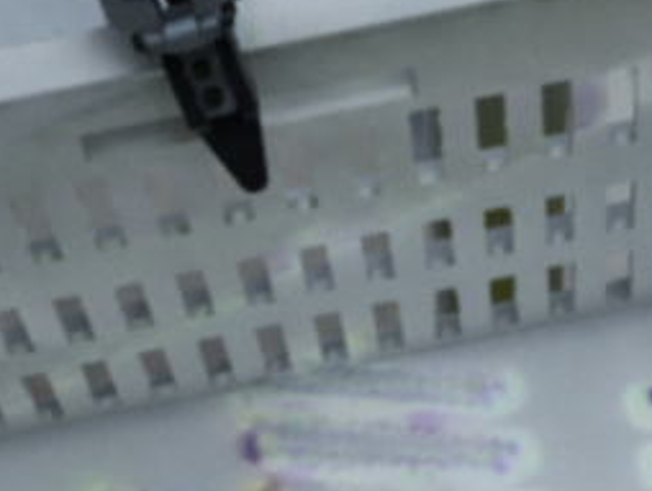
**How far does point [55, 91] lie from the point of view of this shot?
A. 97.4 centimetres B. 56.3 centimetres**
A.

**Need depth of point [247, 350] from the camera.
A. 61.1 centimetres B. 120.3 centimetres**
B.

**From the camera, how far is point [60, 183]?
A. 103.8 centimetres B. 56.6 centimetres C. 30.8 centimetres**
A.

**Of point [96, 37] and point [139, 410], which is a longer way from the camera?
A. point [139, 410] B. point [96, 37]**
A.

